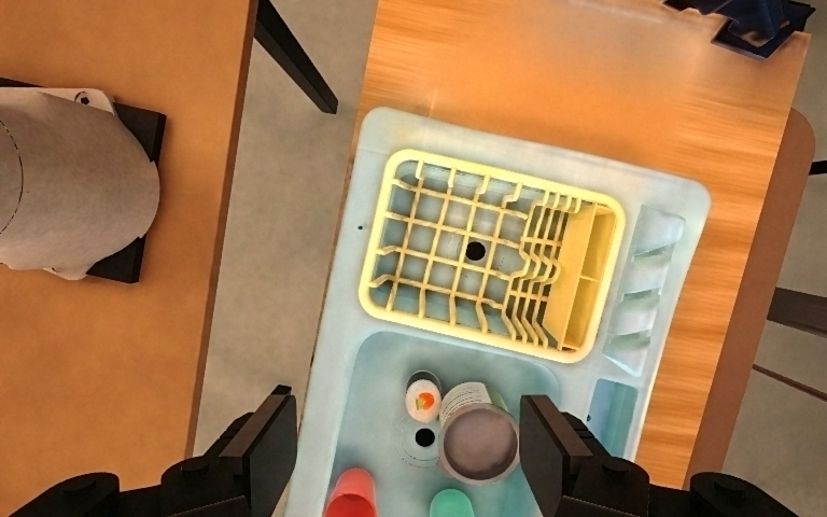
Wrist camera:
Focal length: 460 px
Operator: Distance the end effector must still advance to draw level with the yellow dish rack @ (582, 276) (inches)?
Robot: 8.6 inches
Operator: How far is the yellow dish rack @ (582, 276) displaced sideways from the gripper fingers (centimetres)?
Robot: Right by 12.9 centimetres
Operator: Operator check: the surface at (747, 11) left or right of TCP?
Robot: Right
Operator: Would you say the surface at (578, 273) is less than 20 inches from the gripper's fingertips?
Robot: Yes
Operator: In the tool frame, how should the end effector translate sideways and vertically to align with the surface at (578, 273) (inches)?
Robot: Right by 5.0 inches, up by 0.7 inches
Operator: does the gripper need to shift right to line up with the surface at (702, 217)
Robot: Yes
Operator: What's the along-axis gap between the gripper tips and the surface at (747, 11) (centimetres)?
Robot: 25.2 centimetres
